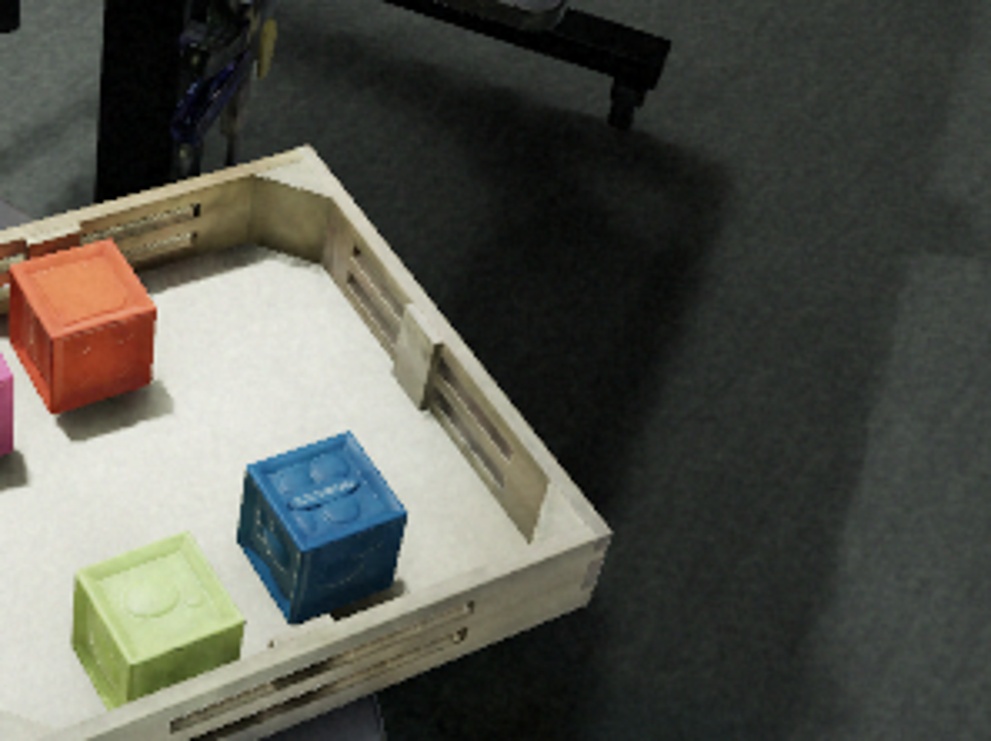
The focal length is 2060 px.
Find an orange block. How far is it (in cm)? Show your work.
Position in the image: (101, 342)
Edge pixels: (62, 250), (103, 398)
Size in the image = √((103 − 62)² + (398 − 250)²) = 154 px
Physical size ≈ 7.4 cm
Depth = focal length × physical size / size in the image = 2060 × 7.4 / 154 = 99.0 cm
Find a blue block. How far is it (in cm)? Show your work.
Position in the image: (291, 539)
Edge pixels: (293, 451), (352, 603)
Size in the image = √((352 − 293)² + (603 − 451)²) = 163 px
Physical size ≈ 7.5 cm
Depth = focal length × physical size / size in the image = 2060 × 7.5 / 163 = 94.8 cm
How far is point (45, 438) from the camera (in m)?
0.978
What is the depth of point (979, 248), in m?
2.347
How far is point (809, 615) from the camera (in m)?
1.918
